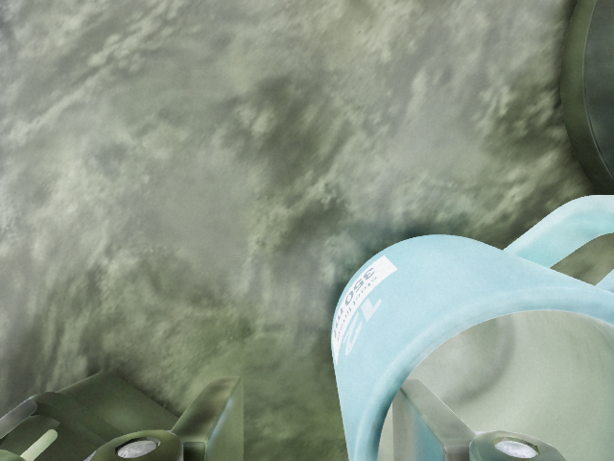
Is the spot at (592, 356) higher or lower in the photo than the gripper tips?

The spot at (592, 356) is higher in the photo.

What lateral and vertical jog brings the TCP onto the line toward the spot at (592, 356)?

I'd say 3.2 inches right and 0.5 inches up.

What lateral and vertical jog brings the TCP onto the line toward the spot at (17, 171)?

I'd say 5.1 inches left and 3.2 inches up.

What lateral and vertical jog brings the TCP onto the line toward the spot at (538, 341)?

I'd say 3.3 inches right and 0.4 inches up.

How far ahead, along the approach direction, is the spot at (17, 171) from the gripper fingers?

2.4 inches forward.

